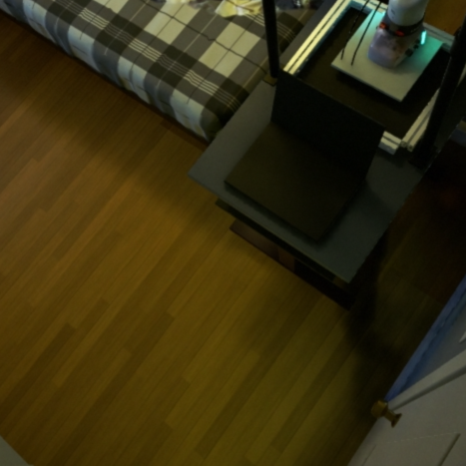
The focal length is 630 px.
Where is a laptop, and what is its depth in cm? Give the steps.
Location: (312, 176)
Endpoints: (272, 214), (335, 98)
Apparent size = √((335 − 272)² + (214 − 98)²) = 132 px
Actual size ≈ 40.6 cm
Depth = focal length × actual size ÷ apparent size = 630 × 40.6 ÷ 132 = 193.8 cm
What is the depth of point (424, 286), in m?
2.660
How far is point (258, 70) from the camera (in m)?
2.518
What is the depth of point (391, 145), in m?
1.964
